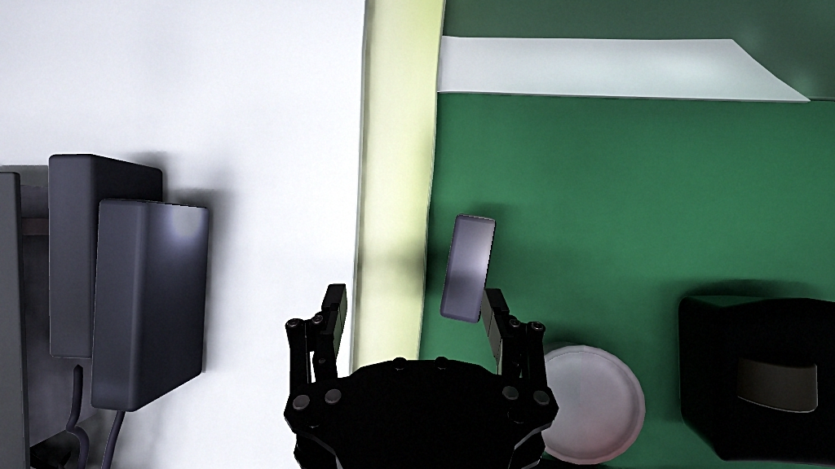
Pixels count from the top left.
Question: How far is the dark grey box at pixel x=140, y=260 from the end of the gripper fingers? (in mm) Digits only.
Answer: 181

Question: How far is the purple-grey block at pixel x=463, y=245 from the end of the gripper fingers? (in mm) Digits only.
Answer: 69

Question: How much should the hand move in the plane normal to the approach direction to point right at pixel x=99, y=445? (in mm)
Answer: left by 269, then down by 186

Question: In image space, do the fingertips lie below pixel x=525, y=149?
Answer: yes

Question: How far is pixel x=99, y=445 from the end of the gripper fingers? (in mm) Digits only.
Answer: 330

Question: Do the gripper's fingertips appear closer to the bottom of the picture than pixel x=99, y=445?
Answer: no

